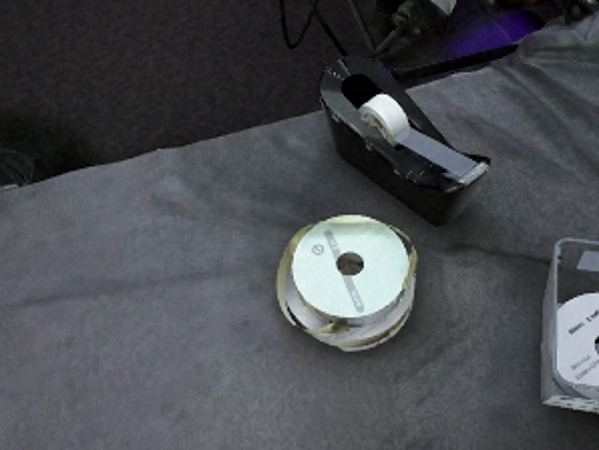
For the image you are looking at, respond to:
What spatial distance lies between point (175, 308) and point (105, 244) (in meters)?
0.089

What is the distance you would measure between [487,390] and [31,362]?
0.336 meters

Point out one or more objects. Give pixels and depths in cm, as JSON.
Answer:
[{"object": "black tape dispenser", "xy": [425, 165], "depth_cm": 47.3}, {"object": "ribbon spool", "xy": [376, 284], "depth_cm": 42.6}, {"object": "tape roll", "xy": [386, 119], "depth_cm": 47.7}]

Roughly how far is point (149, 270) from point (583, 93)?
416mm

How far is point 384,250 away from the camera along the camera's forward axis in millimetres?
439

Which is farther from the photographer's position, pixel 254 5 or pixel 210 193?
pixel 254 5

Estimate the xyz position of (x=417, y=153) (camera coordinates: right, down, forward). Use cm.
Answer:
(9.3, -5.6, 47.8)

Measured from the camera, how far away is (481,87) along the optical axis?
1.862ft

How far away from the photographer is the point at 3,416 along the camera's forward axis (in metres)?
0.448

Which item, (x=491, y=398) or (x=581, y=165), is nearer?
(x=491, y=398)

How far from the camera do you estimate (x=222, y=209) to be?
1.723ft

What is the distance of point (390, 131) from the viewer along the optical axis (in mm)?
479

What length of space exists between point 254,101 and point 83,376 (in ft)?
3.907

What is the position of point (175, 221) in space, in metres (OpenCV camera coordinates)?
(-0.103, -0.002, 0.523)

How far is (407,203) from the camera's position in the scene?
0.502 meters

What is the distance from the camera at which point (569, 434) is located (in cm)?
39.9

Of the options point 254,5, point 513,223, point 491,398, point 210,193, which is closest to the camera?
point 491,398

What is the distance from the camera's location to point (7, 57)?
1.745 m
